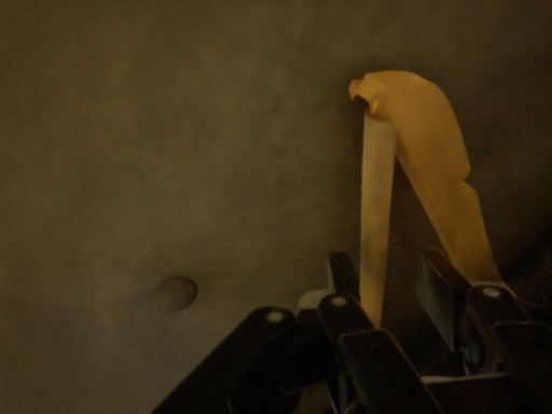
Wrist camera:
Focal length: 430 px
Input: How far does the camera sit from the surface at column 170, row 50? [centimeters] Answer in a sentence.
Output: The surface at column 170, row 50 lies at roughly 13.0 cm from the camera.
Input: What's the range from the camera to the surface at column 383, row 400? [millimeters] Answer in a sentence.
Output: Seen from the camera, the surface at column 383, row 400 lies at a depth of 77 mm.
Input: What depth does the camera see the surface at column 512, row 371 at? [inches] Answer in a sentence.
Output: From the viewpoint of this photo, the surface at column 512, row 371 is 3.4 in away.
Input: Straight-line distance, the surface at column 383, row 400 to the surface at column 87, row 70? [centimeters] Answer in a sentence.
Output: As the crow flies, the surface at column 383, row 400 to the surface at column 87, row 70 is 13.0 cm.
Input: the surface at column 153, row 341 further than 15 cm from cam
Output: yep
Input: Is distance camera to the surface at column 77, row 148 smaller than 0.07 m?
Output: nope
